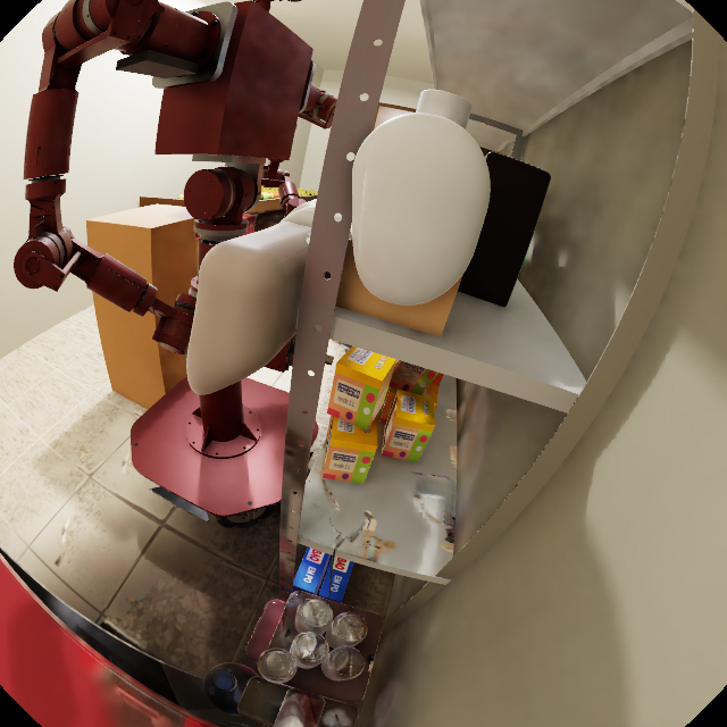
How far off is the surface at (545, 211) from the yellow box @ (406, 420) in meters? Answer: 0.520 meters
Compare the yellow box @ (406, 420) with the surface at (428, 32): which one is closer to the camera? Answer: The surface at (428, 32)
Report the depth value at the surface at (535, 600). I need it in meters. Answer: 0.244 meters
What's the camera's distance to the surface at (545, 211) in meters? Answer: 0.568 meters
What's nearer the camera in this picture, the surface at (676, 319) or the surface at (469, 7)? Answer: The surface at (676, 319)
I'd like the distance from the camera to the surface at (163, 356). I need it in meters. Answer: 1.082 meters
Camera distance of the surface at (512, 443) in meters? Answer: 0.468 meters
